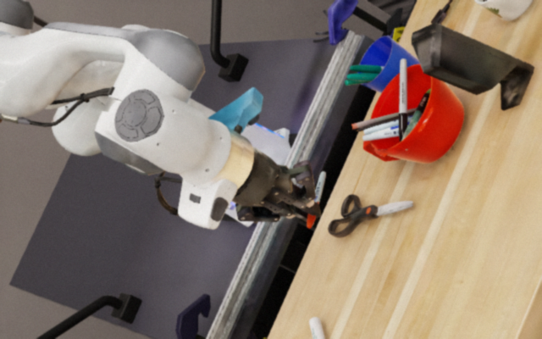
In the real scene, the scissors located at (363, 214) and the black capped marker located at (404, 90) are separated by 0.20 meters, point to point.
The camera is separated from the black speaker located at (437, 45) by 2.06 meters.
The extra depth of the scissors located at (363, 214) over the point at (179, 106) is 0.39 meters.
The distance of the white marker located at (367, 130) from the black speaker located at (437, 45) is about 0.24 meters.
